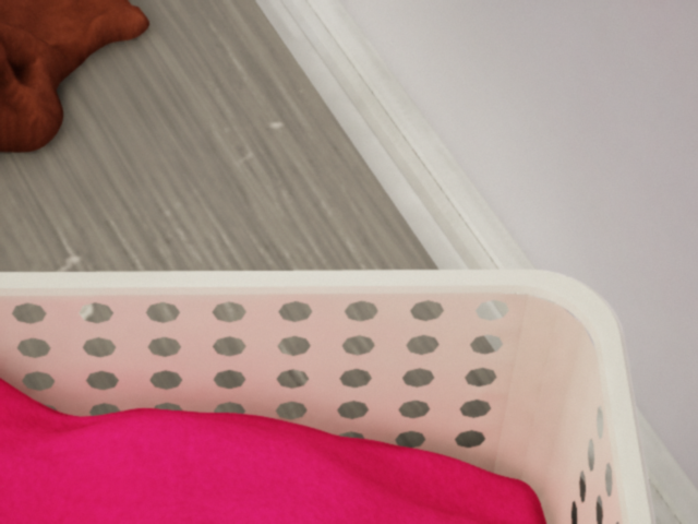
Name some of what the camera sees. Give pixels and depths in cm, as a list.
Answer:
- white plastic basket (540,393): 51.3 cm

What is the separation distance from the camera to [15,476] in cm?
47.6

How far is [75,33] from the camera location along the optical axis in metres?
0.658

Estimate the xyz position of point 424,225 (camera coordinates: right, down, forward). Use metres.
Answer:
(0.024, -0.012, 0.636)

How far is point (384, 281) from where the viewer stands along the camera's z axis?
1.597 ft

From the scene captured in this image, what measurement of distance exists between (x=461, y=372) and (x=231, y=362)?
60 mm

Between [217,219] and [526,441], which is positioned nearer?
[526,441]

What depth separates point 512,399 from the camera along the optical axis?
1.704 feet

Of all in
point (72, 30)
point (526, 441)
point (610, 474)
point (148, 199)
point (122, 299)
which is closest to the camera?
point (122, 299)

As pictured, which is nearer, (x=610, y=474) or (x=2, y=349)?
(x=2, y=349)

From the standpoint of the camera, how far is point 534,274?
49.0 cm

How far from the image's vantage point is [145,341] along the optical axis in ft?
1.629

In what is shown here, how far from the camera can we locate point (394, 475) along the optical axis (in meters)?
0.516

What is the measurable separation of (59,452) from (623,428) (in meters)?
0.136

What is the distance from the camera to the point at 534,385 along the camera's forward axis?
1.680ft

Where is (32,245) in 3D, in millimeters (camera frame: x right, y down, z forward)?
(-97, -5, 604)

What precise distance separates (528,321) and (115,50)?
8.75 inches

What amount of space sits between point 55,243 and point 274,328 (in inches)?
5.21
